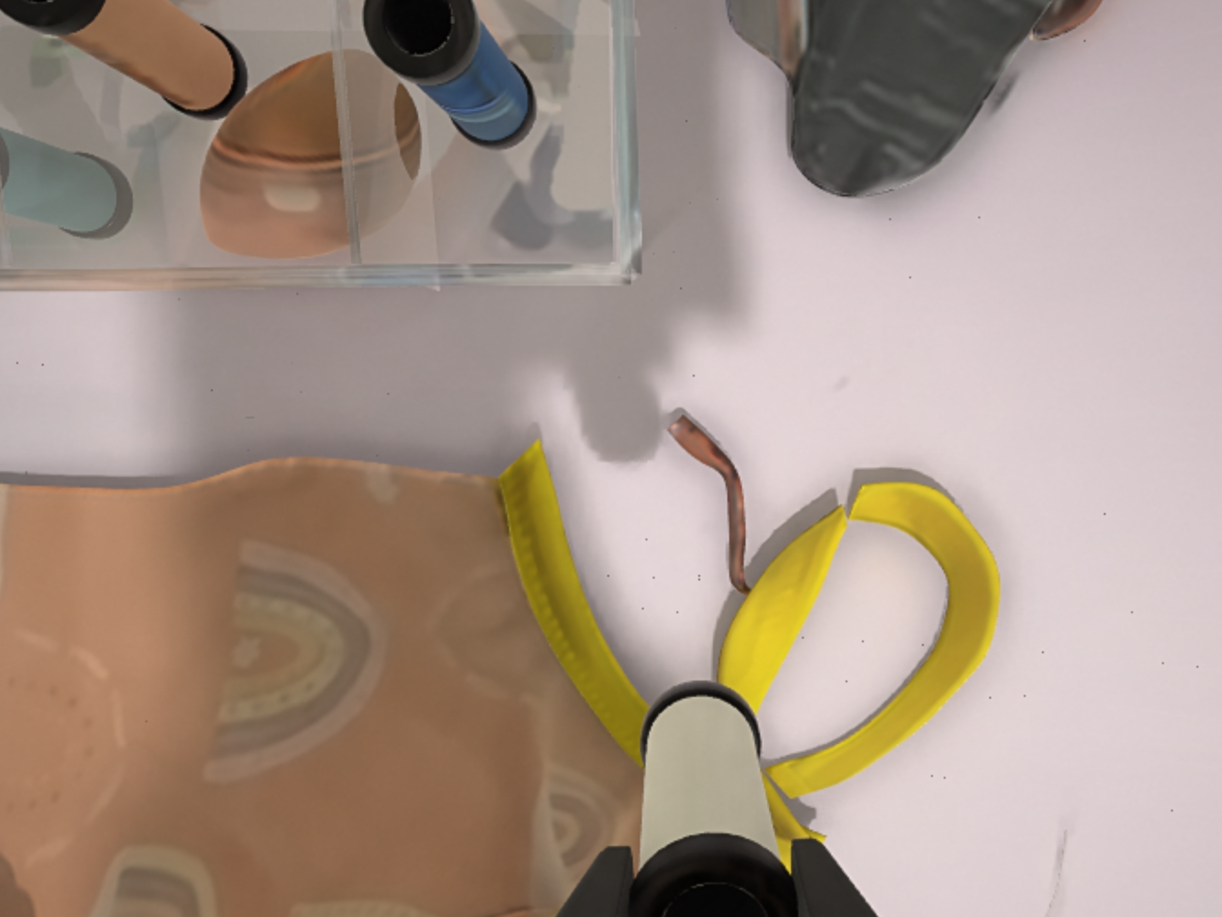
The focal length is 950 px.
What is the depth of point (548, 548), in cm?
21.5
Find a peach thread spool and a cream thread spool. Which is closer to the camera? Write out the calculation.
Peach thread spool: pixel (104, 6), depth ≈ 15.6 cm
Cream thread spool: pixel (699, 872), depth ≈ 9.6 cm
Compare the depths: 9.6 < 15.6
Closer to the camera: cream thread spool
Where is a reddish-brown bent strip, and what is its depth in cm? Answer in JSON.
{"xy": [735, 512], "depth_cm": 21.9}
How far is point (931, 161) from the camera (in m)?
0.207
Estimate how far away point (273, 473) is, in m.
0.215
